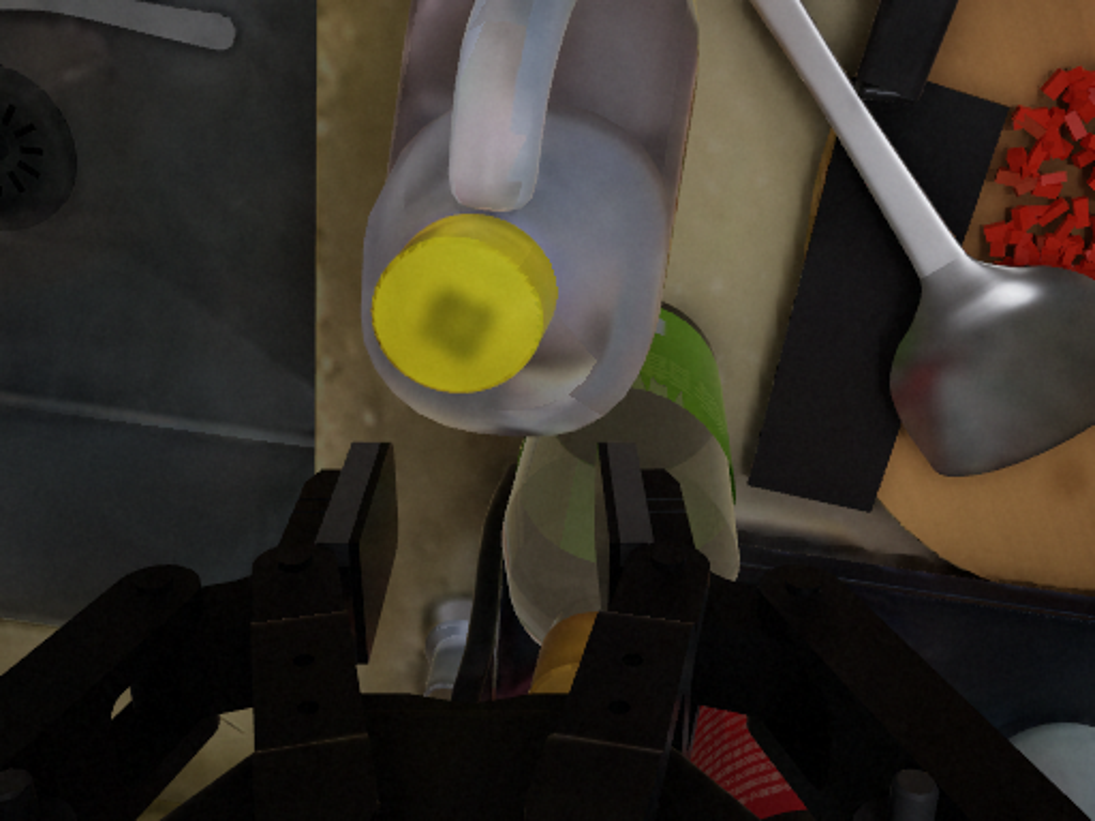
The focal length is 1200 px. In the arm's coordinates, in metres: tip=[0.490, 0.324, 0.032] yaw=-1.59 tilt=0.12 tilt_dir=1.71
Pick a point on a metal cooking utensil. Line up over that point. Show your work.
Metal cooking utensil: pixel (980, 377)
Going straight down, the gripper lands at: (542, 346)
Error right in the picture ≈ 0.148 m
Error up in the picture ≈ -0.084 m
Picture right, in the arm's axes = (cos(yaw), sin(yaw)) = (cos(-1.59), sin(-1.59)) = (-0.019, -1.000)
Picture up, in the arm's axes = (-sin(yaw), cos(yaw)) = (1.000, -0.019)
Move = error right × picture right + error up × picture up = 0.148 × (-0.019, -1.000) + (-0.084) × (1.000, -0.019) = (-0.087, -0.146) m
New position = tip + move = (0.490, 0.324) + (-0.087, -0.146) = (0.403, 0.178) m
Length of the move = √((-0.087)² + (-0.146)²) = 0.170 m
Lined up before moving (within 0.02 m)? 0.170 ≥ 0.02, so no
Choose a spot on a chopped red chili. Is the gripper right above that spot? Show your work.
Chopped red chili: pixel (1019, 161)
Going straight down, the gripper lands at: (542, 346)
Error right in the picture ≈ 0.152 m
Error up in the picture ≈ -0.004 m
Picture right, in the arm's axes = (cos(yaw), sin(yaw)) = (cos(-1.59), sin(-1.59)) = (-0.019, -1.000)
Picture up, in the arm's axes = (-sin(yaw), cos(yaw)) = (1.000, -0.019)
Move = error right × picture right + error up × picture up = 0.152 × (-0.019, -1.000) + (-0.004) × (1.000, -0.019) = (-0.007, -0.152) m
New position = tip + move = (0.490, 0.324) + (-0.007, -0.152) = (0.483, 0.172) m
Length of the move = √((-0.007)² + (-0.152)²) = 0.152 m
Lined up (within 0.02 m)? 0.152 ≥ 0.02, so no
